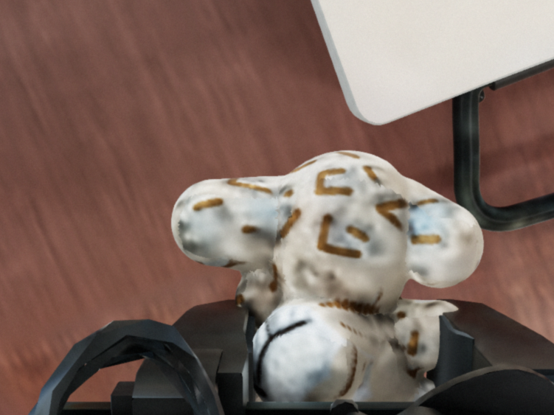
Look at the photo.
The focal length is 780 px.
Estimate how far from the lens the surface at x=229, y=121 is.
29.1 centimeters

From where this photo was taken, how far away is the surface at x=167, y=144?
29.2 centimeters

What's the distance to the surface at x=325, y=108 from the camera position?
29.0 centimeters

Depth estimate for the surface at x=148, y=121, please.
29.1 centimeters

